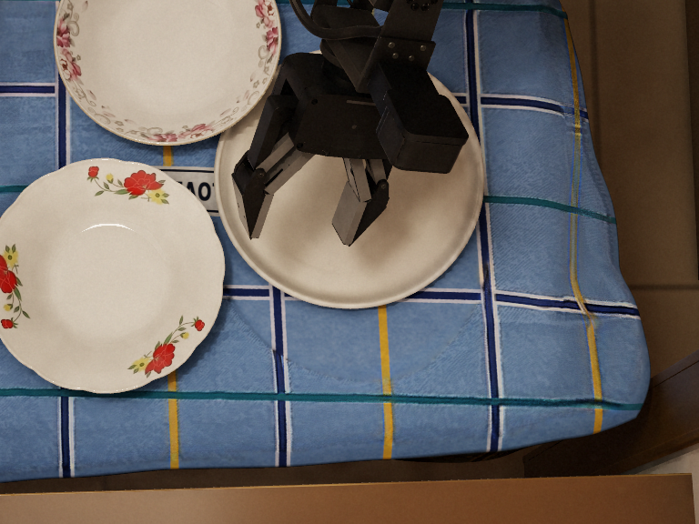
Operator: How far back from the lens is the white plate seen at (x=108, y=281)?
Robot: The z-distance from the camera to the white plate seen at (x=108, y=281) is 1.34 m.
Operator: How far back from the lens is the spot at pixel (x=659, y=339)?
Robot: The z-distance from the camera to the spot at pixel (x=659, y=339) is 2.13 m.
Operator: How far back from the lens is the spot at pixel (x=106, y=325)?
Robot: The z-distance from the camera to the spot at pixel (x=106, y=325) is 1.33 m.
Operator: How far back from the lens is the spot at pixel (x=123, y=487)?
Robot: The z-distance from the camera to the spot at pixel (x=123, y=487) is 2.07 m.
